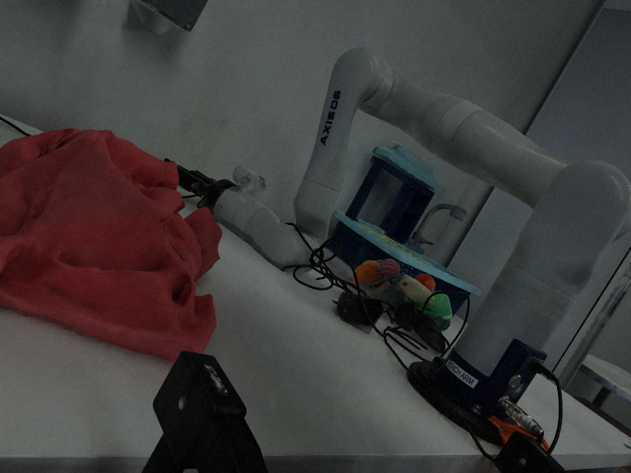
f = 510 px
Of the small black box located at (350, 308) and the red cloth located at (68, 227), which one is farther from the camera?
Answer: The small black box, it's more distant.
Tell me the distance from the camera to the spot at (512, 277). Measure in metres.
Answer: 0.621 m or so.
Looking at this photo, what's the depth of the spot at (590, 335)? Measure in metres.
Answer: Looks like 1.323 m.
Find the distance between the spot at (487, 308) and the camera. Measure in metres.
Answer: The depth is 0.635 m.
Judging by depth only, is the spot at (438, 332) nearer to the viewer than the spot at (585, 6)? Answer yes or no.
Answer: Yes
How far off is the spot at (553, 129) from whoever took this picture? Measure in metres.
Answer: Around 1.543 m.
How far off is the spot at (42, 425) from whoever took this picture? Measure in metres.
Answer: That's 0.256 m.
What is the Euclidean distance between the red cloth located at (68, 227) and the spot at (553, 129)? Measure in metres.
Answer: Approximately 1.511 m.
